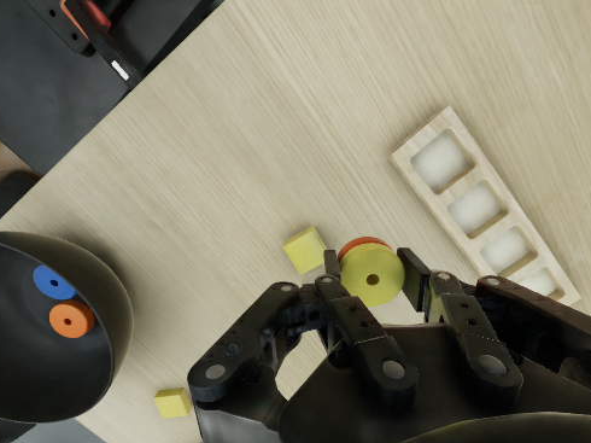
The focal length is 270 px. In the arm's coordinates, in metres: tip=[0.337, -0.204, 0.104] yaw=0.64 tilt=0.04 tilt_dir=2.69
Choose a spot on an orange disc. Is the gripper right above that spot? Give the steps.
Orange disc: at (81, 316)
Going straight down, the gripper lands at: (349, 227)
Error right in the image ≈ -0.256 m
Error up in the image ≈ -0.077 m
Image right, in the arm's axes = (cos(yaw), sin(yaw)) = (cos(0.64), sin(0.64)) = (0.802, 0.597)
Image up, in the arm's axes = (-sin(yaw), cos(yaw)) = (-0.597, 0.802)
Move = error right × image right + error up × image up = -0.256 × (0.802, 0.597) + (-0.077) × (-0.597, 0.802) = (-0.159, -0.215) m
Goal = tip + move = (0.337, -0.204) + (-0.159, -0.215) = (0.178, -0.419) m
Length of the move = √((-0.159)² + (-0.215)²) = 0.267 m
Lined up (within 0.02 m)? 0.267 ≥ 0.02, so no
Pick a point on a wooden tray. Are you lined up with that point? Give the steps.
Wooden tray: at (475, 215)
Going straight down, the gripper lands at: (349, 227)
Error right in the image ≈ 0.107 m
Error up in the image ≈ 0.009 m
Image right, in the arm's axes = (cos(yaw), sin(yaw)) = (cos(0.64), sin(0.64)) = (0.802, 0.597)
Image up, in the arm's axes = (-sin(yaw), cos(yaw)) = (-0.597, 0.802)
Move = error right × image right + error up × image up = 0.107 × (0.802, 0.597) + 0.009 × (-0.597, 0.802) = (0.080, 0.071) m
Goal = tip + move = (0.337, -0.204) + (0.080, 0.071) = (0.417, -0.133) m
Length of the move = √(0.080² + 0.071²) = 0.107 m
Lined up (within 0.02 m)? 0.107 ≥ 0.02, so no
